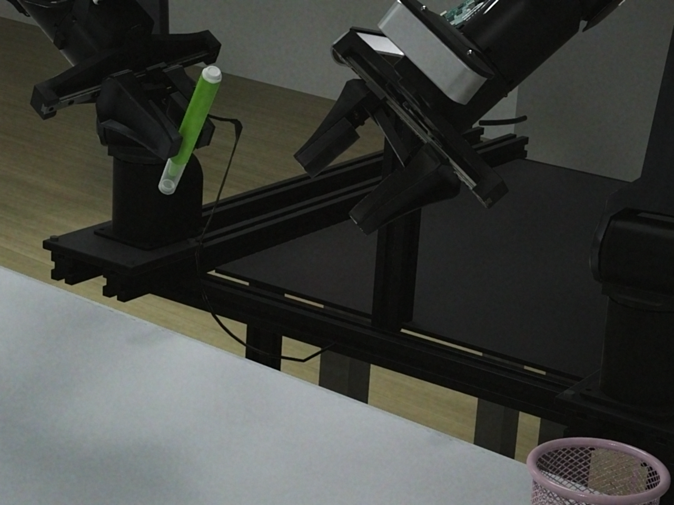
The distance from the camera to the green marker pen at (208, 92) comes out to 1.15 meters.
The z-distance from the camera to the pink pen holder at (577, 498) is 0.95 meters.
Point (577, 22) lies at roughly 1.07 meters from the camera.
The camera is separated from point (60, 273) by 1.66 meters.
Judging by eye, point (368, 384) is 1.79 meters from the camera.
